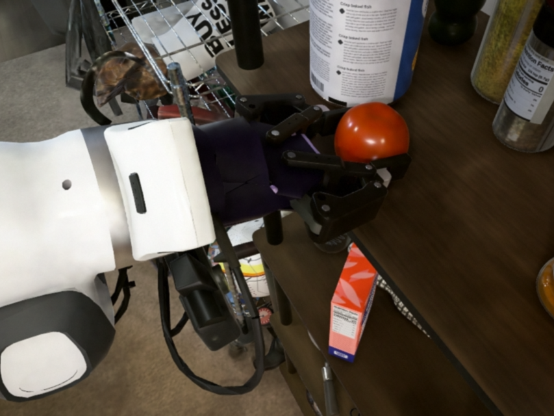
| the pink sugar box @ (354, 293) distance from the spot at (412, 407) | 20.1 centimetres |
| the pink sugar box @ (354, 293)/the spot at (63, 411) closer to camera | the pink sugar box @ (354, 293) |
| the spot at (386, 333) z distance from camera | 64.5 centimetres |
| the spot at (412, 407) vs the spot at (349, 192) nearer camera | the spot at (349, 192) |
| closer to camera (the spot at (272, 47) vs the spot at (510, 184)) | the spot at (510, 184) |
| straight-line distance the spot at (272, 47) to the spot at (386, 333) | 42.1 centimetres |
| camera depth of the spot at (221, 289) | 32.8 centimetres |
